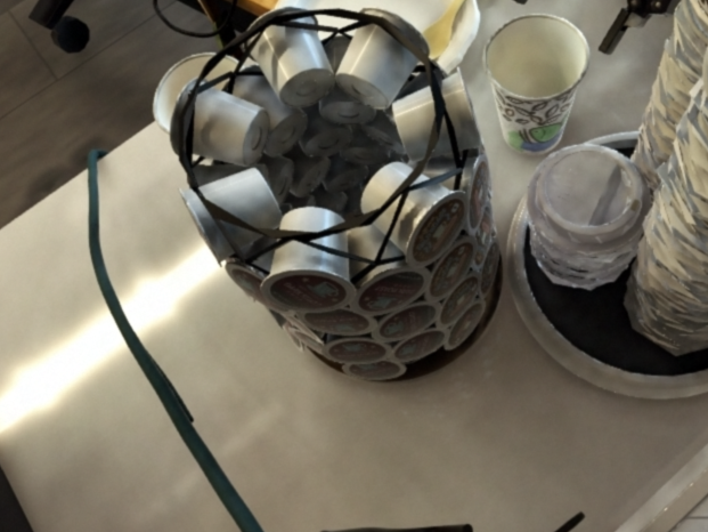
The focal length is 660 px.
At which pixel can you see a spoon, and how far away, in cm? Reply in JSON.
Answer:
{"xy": [441, 31], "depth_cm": 68.7}

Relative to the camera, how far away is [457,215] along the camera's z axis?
361 millimetres

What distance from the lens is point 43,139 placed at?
192.0 cm

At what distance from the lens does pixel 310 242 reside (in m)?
0.346

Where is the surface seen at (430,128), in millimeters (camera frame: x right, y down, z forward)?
(44, -78, 369)

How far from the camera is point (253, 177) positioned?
1.256 feet

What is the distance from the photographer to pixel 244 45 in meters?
0.422

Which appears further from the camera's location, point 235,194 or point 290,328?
point 290,328

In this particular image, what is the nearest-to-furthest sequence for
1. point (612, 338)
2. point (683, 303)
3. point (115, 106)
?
point (683, 303), point (612, 338), point (115, 106)

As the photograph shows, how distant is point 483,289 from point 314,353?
16.5 centimetres

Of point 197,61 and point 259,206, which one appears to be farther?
point 197,61

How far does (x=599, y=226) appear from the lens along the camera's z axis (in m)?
0.459

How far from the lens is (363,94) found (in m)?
0.412

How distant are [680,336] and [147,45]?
6.054ft

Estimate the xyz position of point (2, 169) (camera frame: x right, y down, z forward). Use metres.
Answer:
(-0.939, -0.264, 1.912)

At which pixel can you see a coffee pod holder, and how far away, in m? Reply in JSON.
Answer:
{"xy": [421, 231], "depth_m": 0.343}

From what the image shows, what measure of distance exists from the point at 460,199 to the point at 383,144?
14.1 centimetres

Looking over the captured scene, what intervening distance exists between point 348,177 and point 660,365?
0.294 metres

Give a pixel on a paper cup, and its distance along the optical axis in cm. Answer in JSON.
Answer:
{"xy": [523, 79], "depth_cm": 61.1}

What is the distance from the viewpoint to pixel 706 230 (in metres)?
0.329
